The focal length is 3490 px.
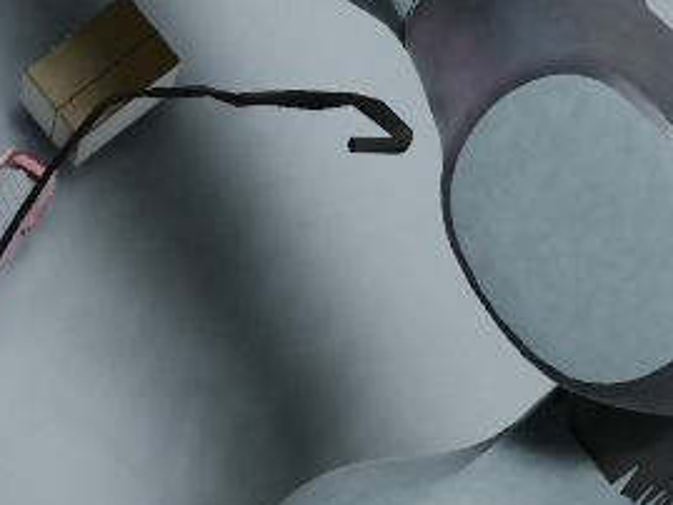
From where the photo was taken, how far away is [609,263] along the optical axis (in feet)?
3.27

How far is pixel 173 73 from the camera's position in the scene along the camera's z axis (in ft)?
4.96

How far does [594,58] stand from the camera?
39.63 inches

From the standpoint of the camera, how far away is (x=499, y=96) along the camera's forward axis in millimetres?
1019

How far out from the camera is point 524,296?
101.3 centimetres

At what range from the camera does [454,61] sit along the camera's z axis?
105.1cm

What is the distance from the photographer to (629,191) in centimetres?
99.4

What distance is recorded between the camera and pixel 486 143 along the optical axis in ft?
3.35
